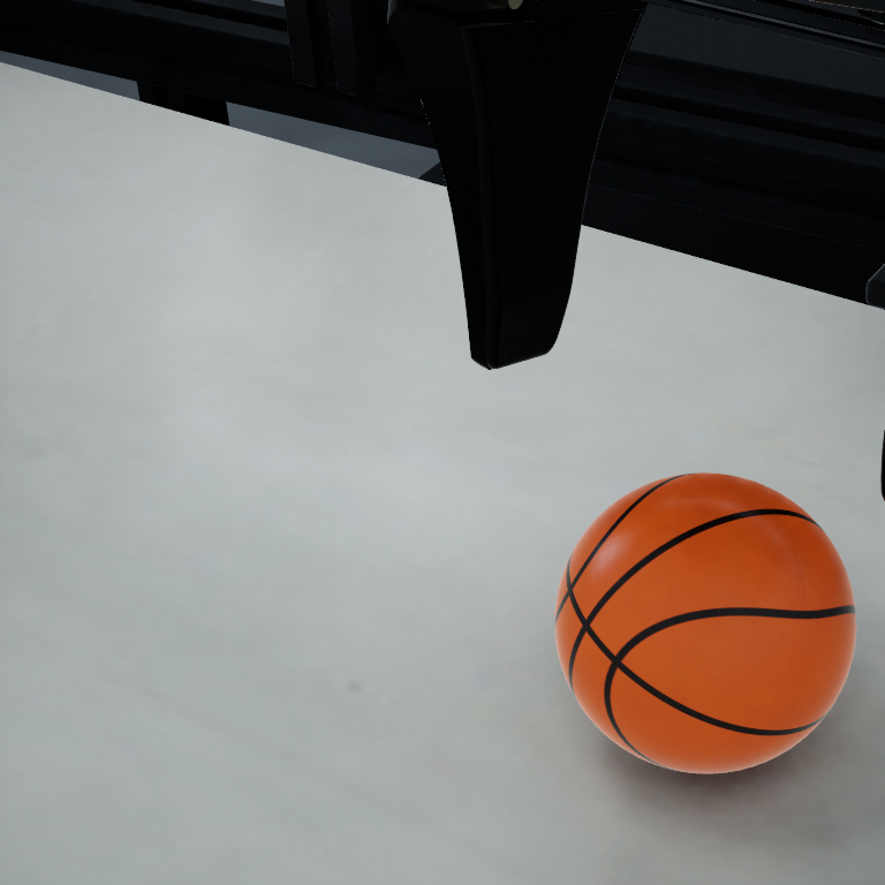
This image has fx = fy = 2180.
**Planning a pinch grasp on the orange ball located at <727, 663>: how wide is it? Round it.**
Around 6 centimeters, I'd say.

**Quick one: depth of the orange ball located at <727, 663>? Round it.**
Somewhere near 41 centimeters.

